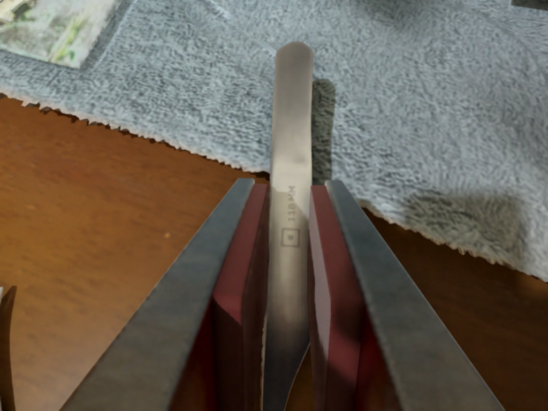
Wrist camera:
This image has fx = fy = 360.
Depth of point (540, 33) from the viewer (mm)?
approximately 122 mm
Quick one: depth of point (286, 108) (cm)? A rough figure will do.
approximately 9 cm
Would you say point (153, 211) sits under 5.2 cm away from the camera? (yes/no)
no
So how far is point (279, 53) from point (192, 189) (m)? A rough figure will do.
approximately 0.05 m
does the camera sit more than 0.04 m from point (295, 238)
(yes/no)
yes
